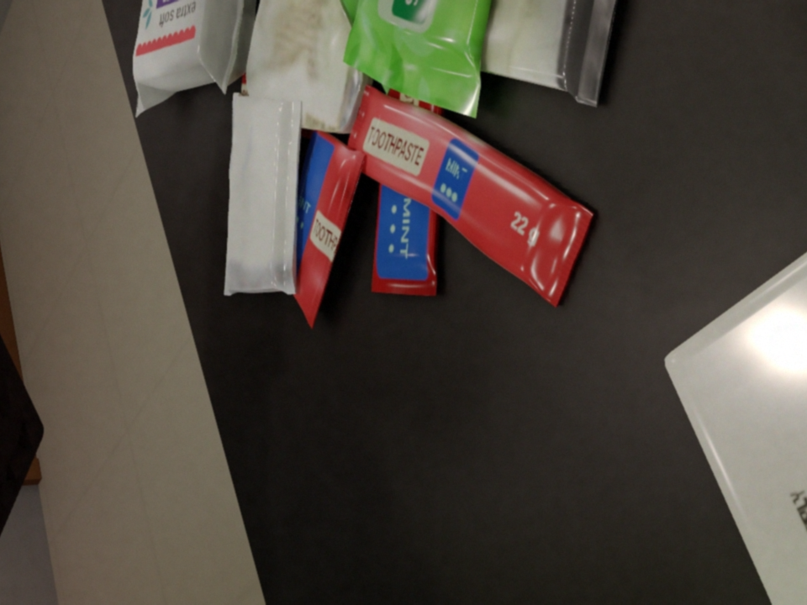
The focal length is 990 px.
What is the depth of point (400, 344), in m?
0.440
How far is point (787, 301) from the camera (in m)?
0.244
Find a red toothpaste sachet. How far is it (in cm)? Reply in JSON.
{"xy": [497, 220], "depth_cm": 38.4}
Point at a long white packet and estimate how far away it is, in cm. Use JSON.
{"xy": [255, 263], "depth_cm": 50.3}
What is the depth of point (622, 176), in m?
0.350
